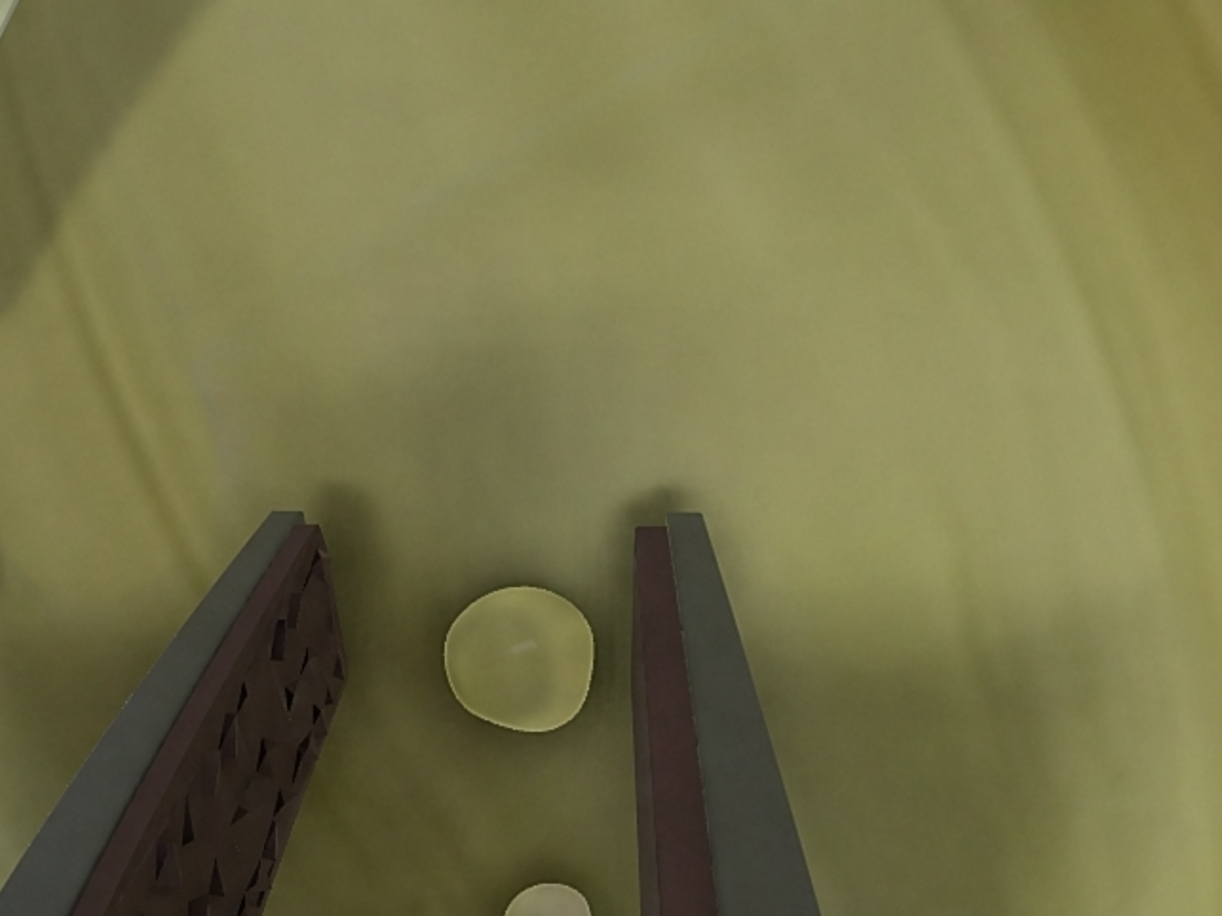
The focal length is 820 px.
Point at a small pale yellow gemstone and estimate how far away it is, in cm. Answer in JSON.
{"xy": [540, 679], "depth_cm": 8.6}
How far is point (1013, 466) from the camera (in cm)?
9.1
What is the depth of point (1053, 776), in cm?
9.7
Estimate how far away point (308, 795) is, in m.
0.096
